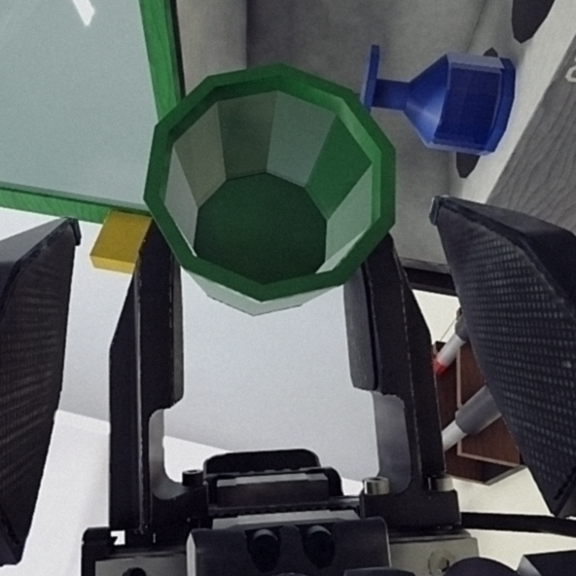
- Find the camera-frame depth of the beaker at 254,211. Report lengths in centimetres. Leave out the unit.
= 14.6
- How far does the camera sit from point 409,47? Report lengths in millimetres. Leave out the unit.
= 348
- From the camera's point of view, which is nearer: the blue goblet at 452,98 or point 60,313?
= point 60,313
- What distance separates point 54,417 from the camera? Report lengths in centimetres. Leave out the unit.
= 8.5
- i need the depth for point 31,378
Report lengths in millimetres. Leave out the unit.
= 75
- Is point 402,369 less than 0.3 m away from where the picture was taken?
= yes
